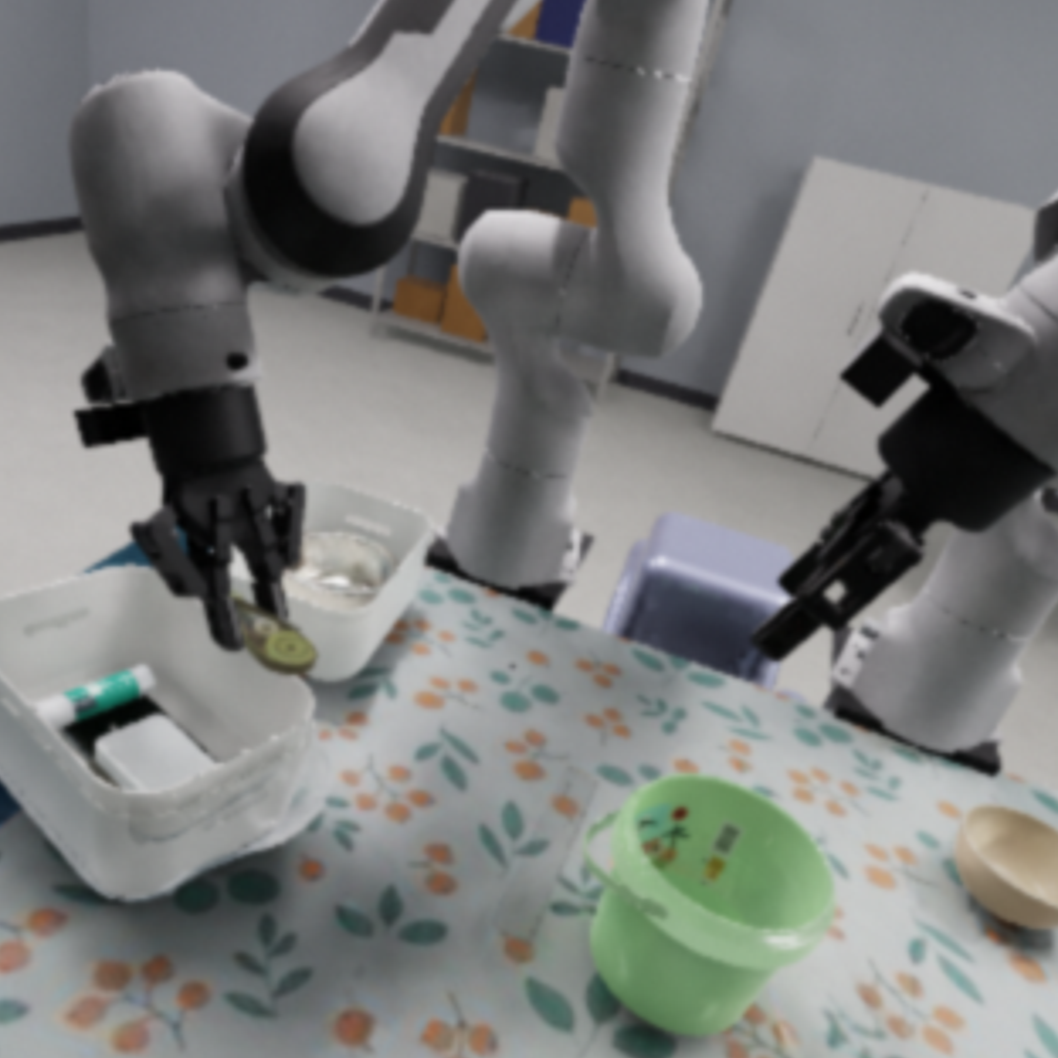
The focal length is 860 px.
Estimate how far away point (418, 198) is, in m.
0.486
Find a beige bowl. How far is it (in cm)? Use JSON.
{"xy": [1029, 866], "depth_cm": 77.9}
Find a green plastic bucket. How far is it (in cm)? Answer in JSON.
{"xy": [761, 896], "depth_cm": 63.3}
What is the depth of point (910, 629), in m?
0.914
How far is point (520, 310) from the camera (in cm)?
88.0
